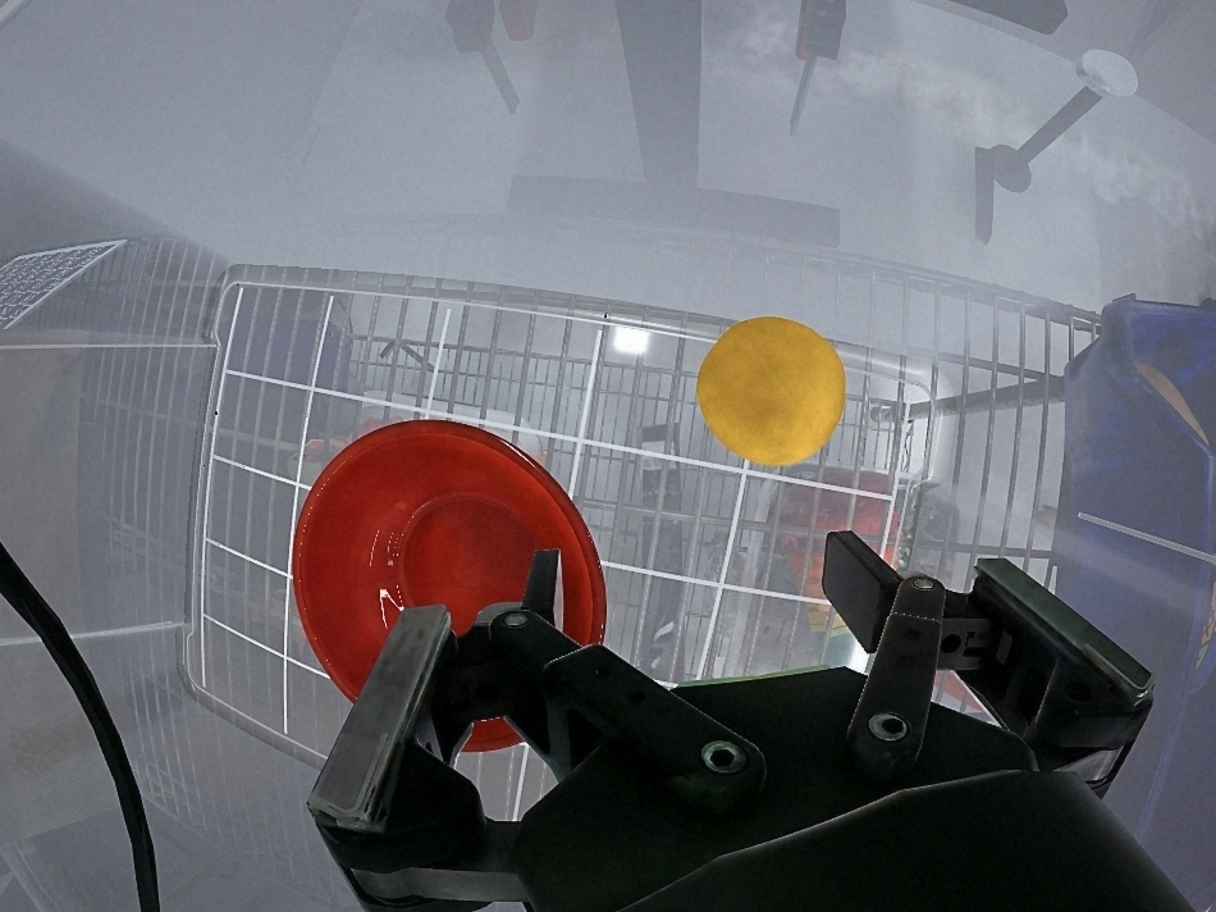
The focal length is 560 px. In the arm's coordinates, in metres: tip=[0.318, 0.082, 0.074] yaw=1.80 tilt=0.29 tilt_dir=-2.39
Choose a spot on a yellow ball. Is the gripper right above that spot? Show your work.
Yellow ball: at (749, 388)
Going straight down, the gripper lands at: (688, 514)
Gap right in the image: about 0.025 m
Gap up in the image: about 0.056 m
Image right, in the arm's axes = (cos(yaw), sin(yaw)) = (cos(1.80), sin(1.80)) = (-0.227, 0.974)
Image up, in the arm's axes = (-sin(yaw), cos(yaw)) = (-0.974, -0.227)
Move = gap right * image right + gap up * image up = 0.025 * (-0.227, 0.974) + 0.056 * (-0.974, -0.227) = (-0.060, 0.012) m
Target = tip + move = (0.318, 0.082) + (-0.060, 0.012) = (0.258, 0.094) m
Distance to move = sqrt((-0.060)^2 + 0.012^2) = 0.061 m
Lined up (within 0.02 m)? 0.061 >= 0.02, so no
